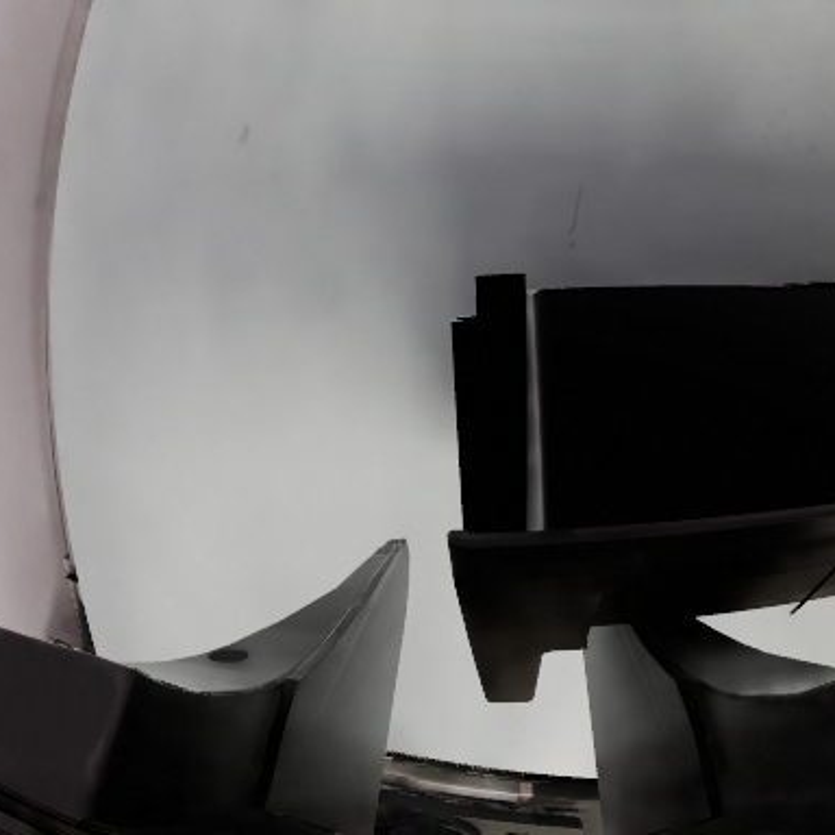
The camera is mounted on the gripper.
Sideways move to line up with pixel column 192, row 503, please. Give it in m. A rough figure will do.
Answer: Estimate: 0.15 meters to the left.
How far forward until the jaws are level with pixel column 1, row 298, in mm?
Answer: I'd say 126 millimeters.
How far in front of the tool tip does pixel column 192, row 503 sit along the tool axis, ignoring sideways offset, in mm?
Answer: 68 millimeters.
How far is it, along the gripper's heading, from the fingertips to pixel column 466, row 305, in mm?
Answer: 107 millimeters along the approach axis.
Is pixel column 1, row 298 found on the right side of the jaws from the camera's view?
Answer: No
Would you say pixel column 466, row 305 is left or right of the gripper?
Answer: Left.
